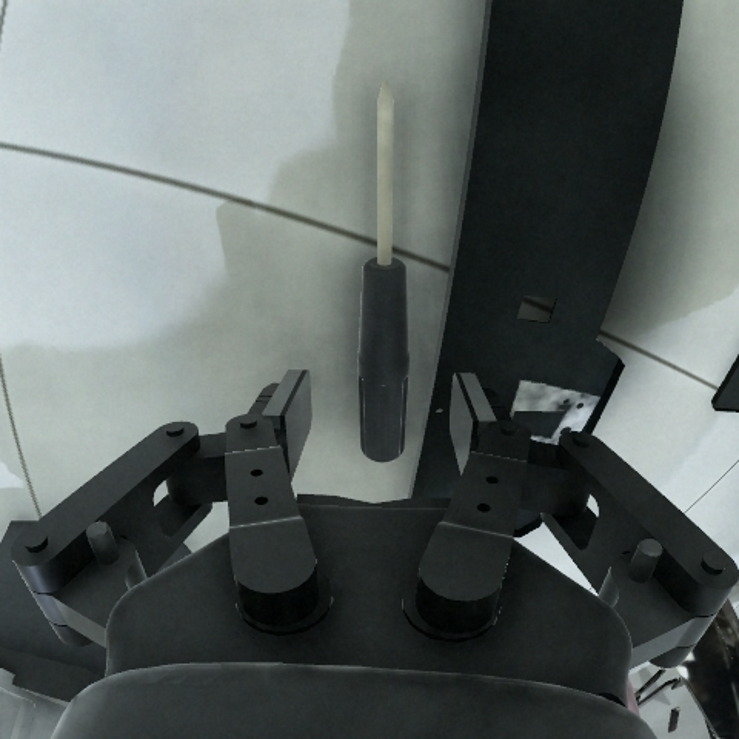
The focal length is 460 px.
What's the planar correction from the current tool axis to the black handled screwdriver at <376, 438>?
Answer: 0.2 cm to the left, 1.9 cm down
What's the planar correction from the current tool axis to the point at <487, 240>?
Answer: 3.4 cm to the right, 5.4 cm up
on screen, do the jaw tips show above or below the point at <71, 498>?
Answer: above
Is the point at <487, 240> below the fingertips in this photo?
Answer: no
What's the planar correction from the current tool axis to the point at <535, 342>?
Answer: 5.7 cm to the right, 1.6 cm up
